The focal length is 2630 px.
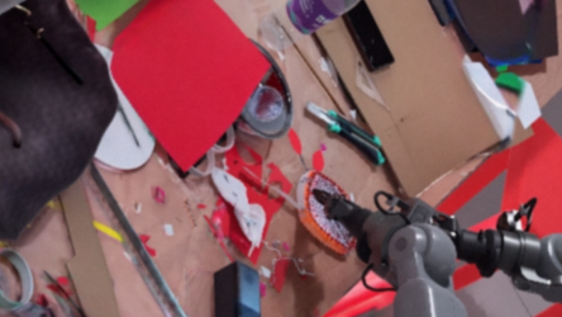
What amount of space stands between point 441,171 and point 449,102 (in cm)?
16.6

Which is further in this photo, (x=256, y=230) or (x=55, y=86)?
(x=256, y=230)

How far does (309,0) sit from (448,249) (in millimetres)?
527

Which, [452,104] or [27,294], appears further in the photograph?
[452,104]

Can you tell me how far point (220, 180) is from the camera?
3.875m

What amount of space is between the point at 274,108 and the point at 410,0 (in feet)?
2.055

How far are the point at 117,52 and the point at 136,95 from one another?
70 millimetres

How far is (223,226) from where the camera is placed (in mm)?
3850

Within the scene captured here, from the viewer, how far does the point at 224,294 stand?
12.287 feet

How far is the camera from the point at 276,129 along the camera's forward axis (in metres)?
3.996

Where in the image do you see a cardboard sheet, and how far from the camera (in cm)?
(456, 126), 448.0 cm

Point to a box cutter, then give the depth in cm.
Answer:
(332, 121), 416.6 cm

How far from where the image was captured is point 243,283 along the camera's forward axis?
374.5cm

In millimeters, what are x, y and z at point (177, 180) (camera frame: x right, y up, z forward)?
(-150, -32, 3807)

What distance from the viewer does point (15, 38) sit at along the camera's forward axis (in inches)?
136.69

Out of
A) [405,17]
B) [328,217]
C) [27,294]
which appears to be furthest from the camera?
[405,17]

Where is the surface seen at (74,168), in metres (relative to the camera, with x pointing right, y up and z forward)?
(-0.277, -0.013, 3.518)

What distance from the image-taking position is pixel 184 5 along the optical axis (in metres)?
3.951

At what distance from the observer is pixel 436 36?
455.1cm
